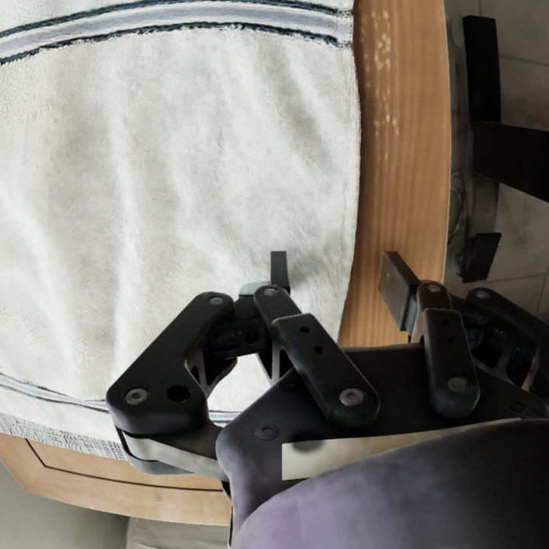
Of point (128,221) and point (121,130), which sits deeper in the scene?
Point (128,221).
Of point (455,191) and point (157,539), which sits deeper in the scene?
Point (455,191).
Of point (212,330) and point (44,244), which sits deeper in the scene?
Point (44,244).
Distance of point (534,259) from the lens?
874 mm.
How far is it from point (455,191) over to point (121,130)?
827 mm.
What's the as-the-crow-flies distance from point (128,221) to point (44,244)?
46 mm.
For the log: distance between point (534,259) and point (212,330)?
1089 mm.
